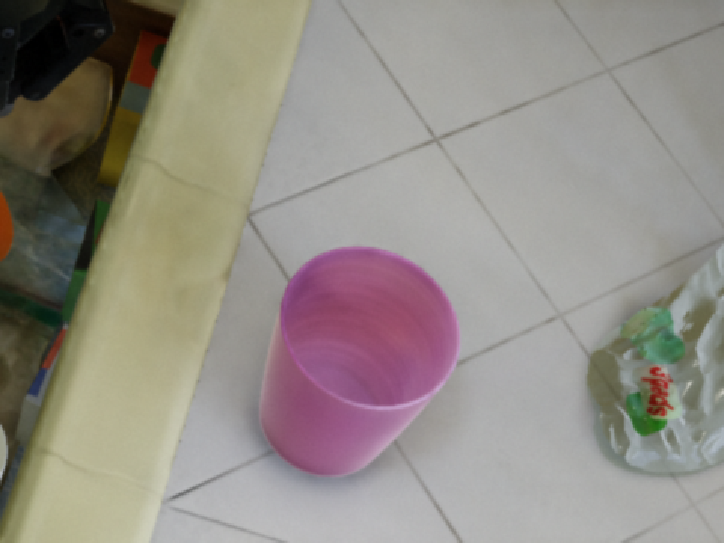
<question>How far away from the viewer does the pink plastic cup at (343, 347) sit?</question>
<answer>Somewhere near 890 millimetres.</answer>
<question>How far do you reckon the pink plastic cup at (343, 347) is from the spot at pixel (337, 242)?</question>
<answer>About 68 millimetres.</answer>
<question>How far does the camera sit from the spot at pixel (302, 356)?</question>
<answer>About 891 millimetres from the camera.</answer>
